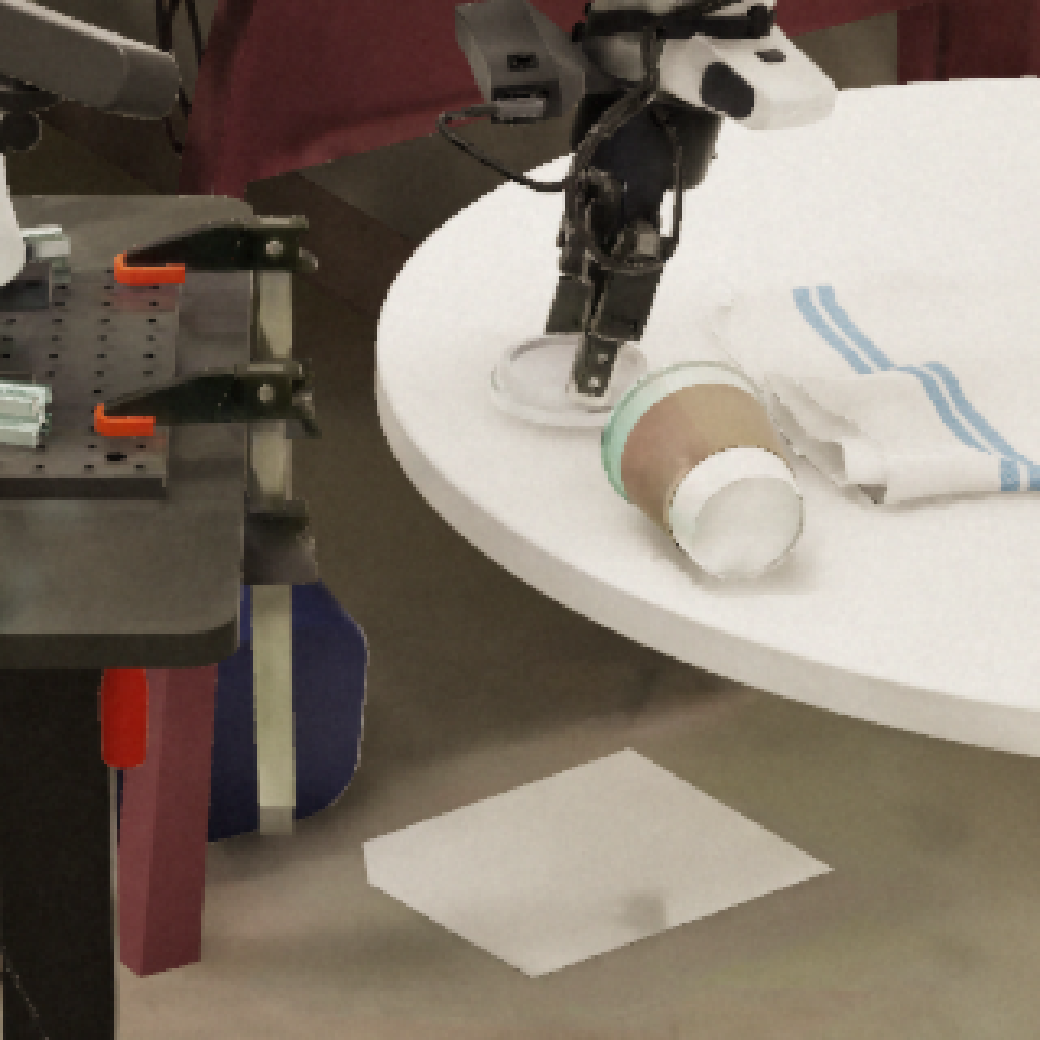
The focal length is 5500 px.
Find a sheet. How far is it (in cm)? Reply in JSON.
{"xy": [635, 846], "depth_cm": 405.2}
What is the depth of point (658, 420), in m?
2.690
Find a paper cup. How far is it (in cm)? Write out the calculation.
Pixel: (742, 505)
Opposite edges: (633, 383), (795, 545)
Size in pixels = √((795 - 633)² + (545 - 383)²) = 229 px
Physical size ≈ 11.5 cm
Depth = focal length · physical size / size in pixels = 5500 · 11.5 / 229 = 276.2 cm
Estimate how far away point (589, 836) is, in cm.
406.6
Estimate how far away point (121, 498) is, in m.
2.766
